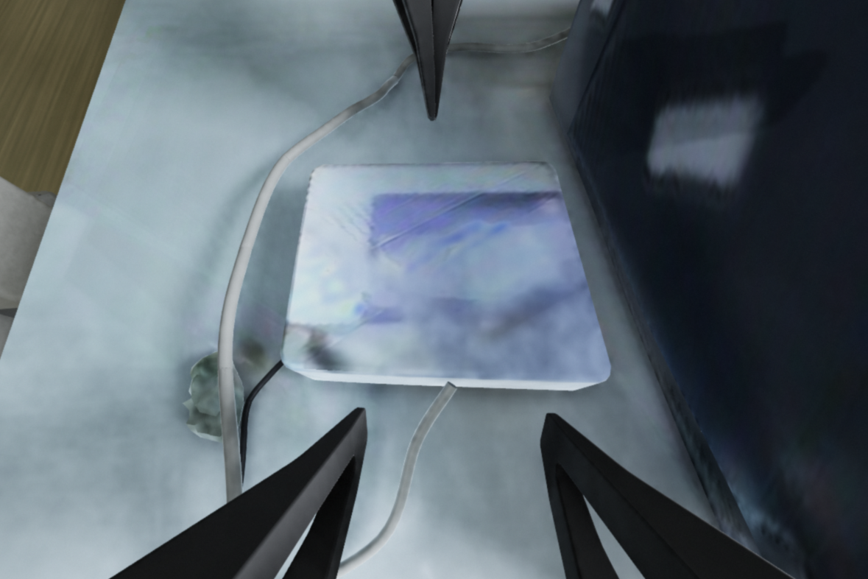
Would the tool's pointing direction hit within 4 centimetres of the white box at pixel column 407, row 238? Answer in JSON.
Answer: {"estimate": false}
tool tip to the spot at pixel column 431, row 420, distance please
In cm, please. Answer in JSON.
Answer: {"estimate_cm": 2.9}
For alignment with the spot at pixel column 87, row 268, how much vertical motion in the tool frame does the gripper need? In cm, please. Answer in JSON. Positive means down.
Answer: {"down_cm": -2.0}
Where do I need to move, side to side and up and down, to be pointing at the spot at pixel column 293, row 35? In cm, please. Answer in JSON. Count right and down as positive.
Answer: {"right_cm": -13.8, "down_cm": -17.2}
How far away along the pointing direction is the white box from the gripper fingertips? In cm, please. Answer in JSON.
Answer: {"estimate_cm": 7.7}
